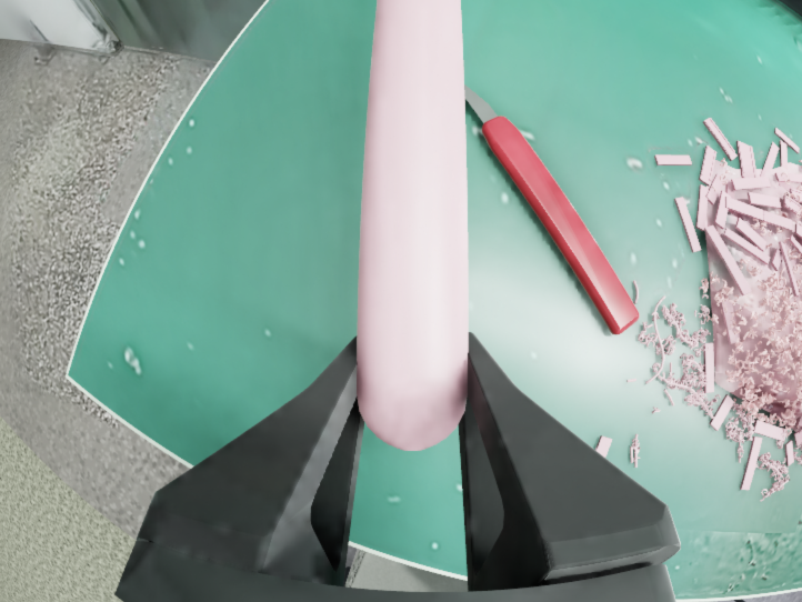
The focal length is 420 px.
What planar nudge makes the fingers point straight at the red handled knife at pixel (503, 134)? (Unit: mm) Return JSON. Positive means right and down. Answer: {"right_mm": 40, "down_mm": -33}
